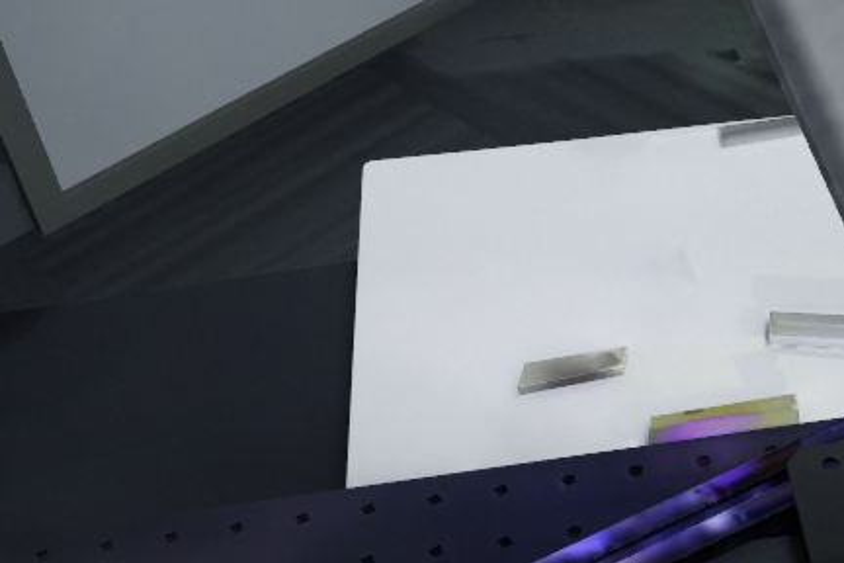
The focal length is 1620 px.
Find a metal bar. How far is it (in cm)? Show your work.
Pixel: (725, 415)
Edges: (648, 431), (798, 408)
Size in the image = sqrt((798 - 648)^2 + (431 - 408)^2) = 152 px
Real size ≈ 5.8 cm
Distance = focal length * real size / size in the image = 1620 * 5.8 / 152 = 61.8 cm
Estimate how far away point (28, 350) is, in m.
0.733
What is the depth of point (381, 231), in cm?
75.1
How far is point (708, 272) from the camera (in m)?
0.695
